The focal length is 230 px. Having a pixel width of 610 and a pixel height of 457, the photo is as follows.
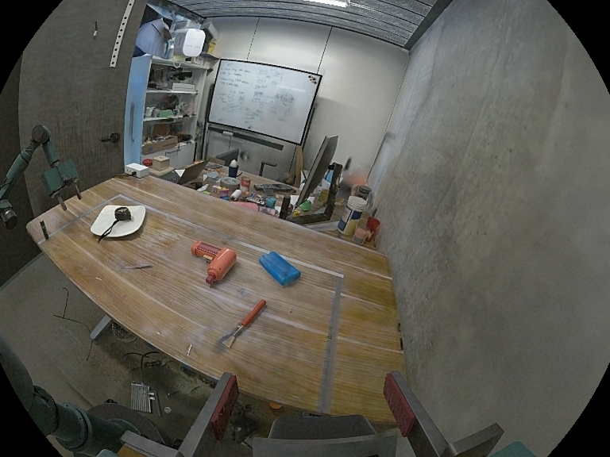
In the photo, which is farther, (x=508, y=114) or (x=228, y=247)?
(x=228, y=247)

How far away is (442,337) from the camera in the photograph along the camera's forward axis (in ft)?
1.410

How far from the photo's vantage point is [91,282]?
43.7 centimetres

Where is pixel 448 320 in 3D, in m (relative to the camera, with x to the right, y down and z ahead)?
(0.336, 0.217, 0.435)

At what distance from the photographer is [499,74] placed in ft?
1.290

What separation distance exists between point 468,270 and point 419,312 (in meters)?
0.210

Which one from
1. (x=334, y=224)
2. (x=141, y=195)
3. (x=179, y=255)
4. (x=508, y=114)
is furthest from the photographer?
(x=334, y=224)

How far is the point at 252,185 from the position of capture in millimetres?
1561

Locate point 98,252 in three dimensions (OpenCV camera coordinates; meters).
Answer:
(-0.668, 0.078, 0.525)

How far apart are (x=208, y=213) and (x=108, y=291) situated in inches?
20.96

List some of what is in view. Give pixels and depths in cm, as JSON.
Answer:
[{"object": "laptop", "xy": [171, 175], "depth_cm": 133.5}, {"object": "wipes canister", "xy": [355, 210], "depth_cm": 123.5}, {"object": "orange toy drill", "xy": [218, 268], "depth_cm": 60.1}, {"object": "black tape measure", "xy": [121, 211], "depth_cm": 66.2}]

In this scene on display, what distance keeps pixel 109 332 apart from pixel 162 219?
1.042 meters

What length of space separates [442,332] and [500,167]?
16.56 inches

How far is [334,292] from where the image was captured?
714 millimetres

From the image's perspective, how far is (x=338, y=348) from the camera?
533 mm

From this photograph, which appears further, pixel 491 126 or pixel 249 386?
pixel 491 126

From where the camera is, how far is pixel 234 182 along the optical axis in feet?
4.662

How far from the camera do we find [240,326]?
51.7 centimetres
